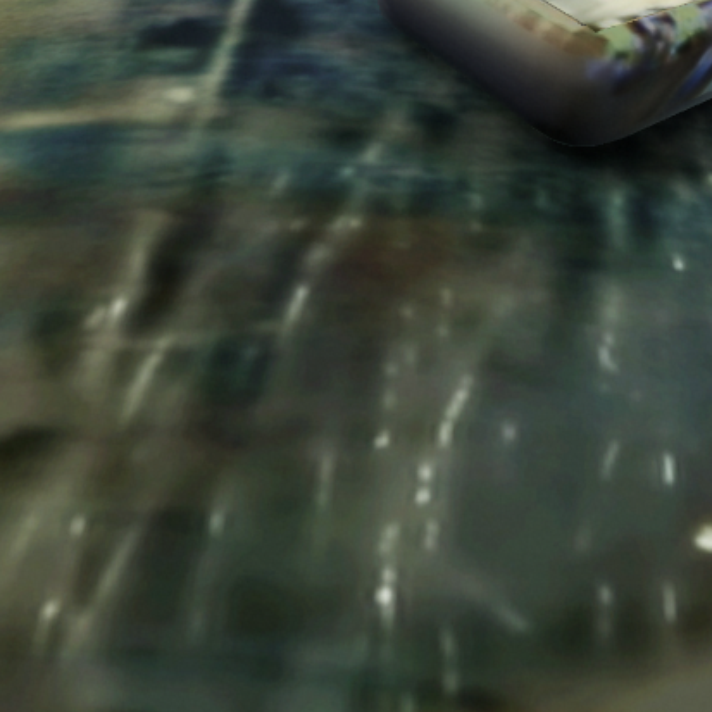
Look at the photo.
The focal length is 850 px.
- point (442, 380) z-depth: 10.5 inches
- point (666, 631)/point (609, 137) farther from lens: Point (609, 137)
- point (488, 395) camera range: 10.3 inches
